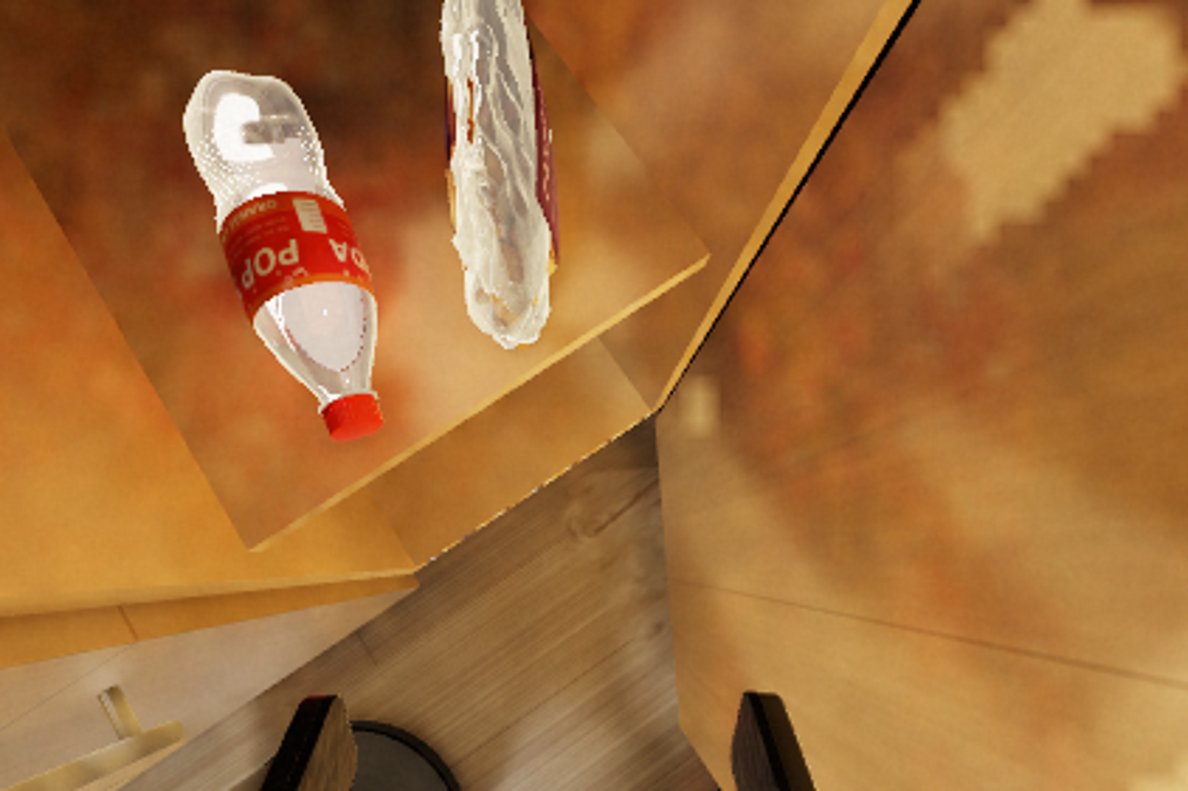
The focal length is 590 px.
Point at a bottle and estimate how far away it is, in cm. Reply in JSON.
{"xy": [257, 181], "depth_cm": 32.3}
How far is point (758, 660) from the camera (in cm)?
39.0
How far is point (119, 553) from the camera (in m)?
0.258
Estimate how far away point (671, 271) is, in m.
0.393
